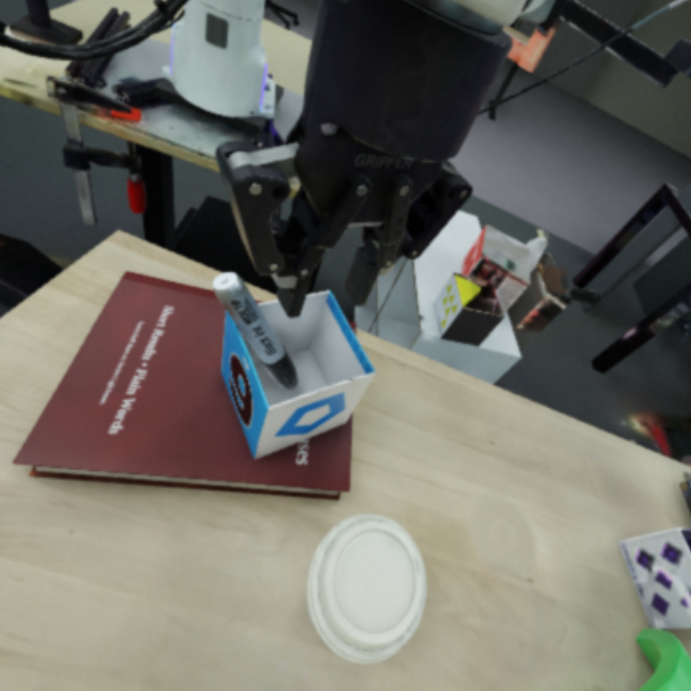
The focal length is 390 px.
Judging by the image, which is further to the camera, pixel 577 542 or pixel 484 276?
pixel 484 276

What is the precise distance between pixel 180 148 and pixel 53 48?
1.462 ft

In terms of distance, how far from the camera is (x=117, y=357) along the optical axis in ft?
1.208

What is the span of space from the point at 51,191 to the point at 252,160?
1.977 metres

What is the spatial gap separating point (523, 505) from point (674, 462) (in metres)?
0.307

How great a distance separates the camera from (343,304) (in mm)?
1776

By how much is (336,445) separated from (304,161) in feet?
0.873

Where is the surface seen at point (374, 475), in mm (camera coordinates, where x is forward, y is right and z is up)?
(402, 36, -131)

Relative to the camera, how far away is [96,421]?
1.095 ft

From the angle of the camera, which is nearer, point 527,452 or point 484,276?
point 527,452

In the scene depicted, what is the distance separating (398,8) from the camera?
0.116m

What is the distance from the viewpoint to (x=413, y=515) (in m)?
0.387

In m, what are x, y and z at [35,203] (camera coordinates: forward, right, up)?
(1.657, -1.158, 0.554)

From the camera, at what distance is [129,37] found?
0.915ft

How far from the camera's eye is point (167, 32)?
2.999ft

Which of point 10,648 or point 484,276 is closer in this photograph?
point 10,648

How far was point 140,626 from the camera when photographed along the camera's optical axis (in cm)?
29.8
